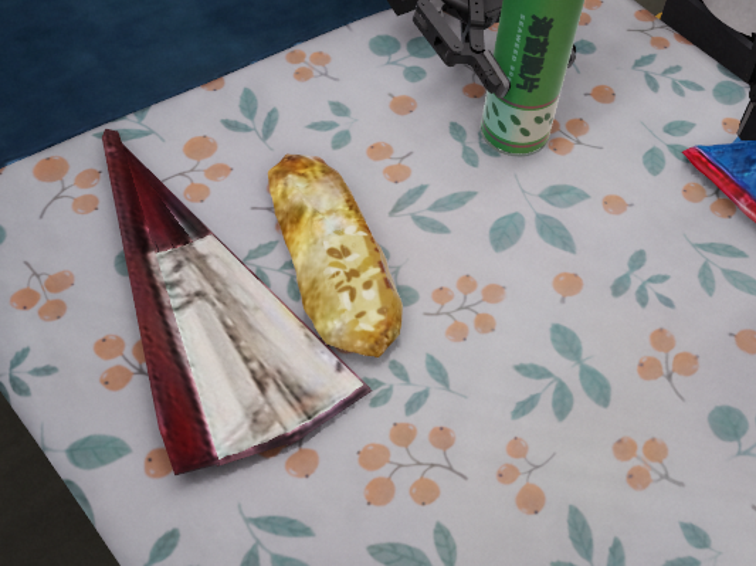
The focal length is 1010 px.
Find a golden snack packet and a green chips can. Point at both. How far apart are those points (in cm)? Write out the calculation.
Golden snack packet: pixel (363, 284), depth ≈ 80.1 cm
Green chips can: pixel (541, 71), depth ≈ 84.2 cm
Offset across the image ≈ 22.7 cm
Depth offset = 84.2 − 80.1 = 4.1 cm
Straight-line distance = √(offset across the image² + depth offset²) = √(22.7² + 4.1²) = 23.1 cm
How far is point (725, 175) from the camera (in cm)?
92.1
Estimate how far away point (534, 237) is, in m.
0.877
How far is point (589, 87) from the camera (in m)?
0.992
